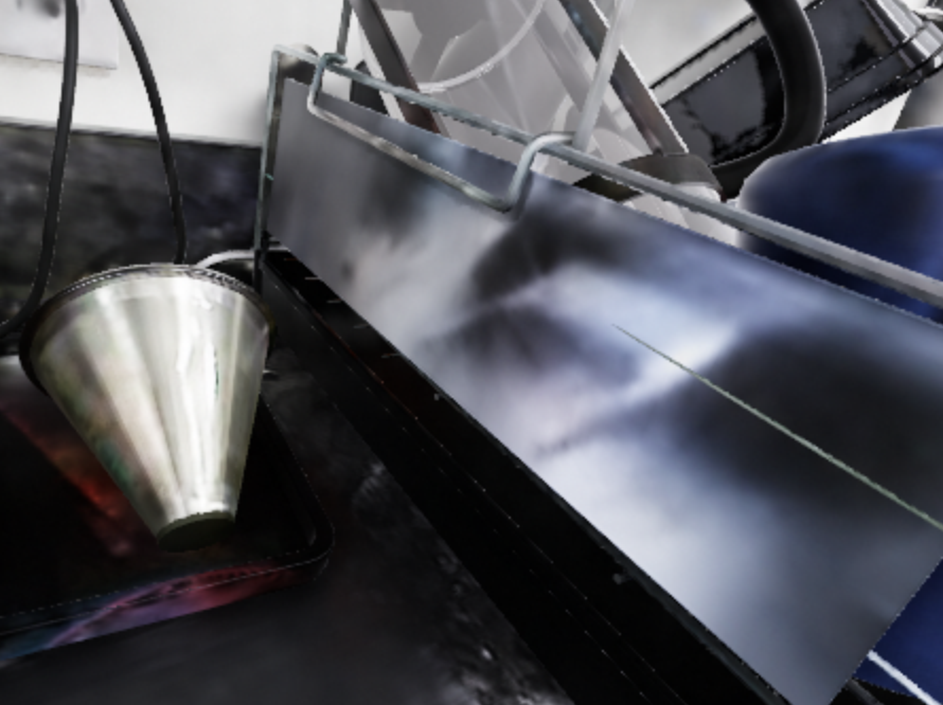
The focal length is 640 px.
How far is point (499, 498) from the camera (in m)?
0.290
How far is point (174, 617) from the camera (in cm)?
21.7
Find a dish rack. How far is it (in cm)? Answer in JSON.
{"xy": [638, 405], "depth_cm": 16.7}
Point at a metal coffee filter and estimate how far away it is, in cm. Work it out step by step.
Position in the image: (168, 380)
Endpoints: (96, 275), (244, 465)
Apparent span = √((244 - 96)² + (465 - 275)²) = 241 px
Physical span ≈ 8.6 cm
Distance = focal length × physical span / apparent span = 640 × 8.6 / 241 = 22.8 cm
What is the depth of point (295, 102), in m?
0.332
